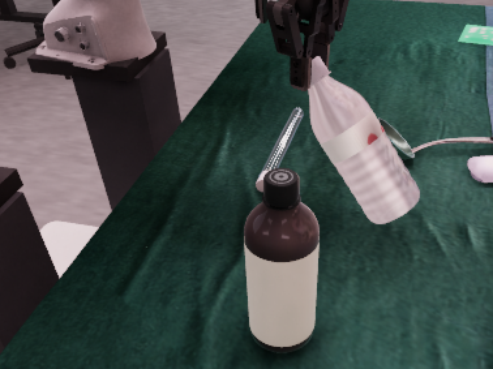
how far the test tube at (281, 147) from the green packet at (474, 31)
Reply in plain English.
My estimate is 60.0 centimetres.
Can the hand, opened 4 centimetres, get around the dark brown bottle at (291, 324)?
No.
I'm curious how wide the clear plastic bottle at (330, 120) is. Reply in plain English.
Somewhere near 6.5 centimetres.
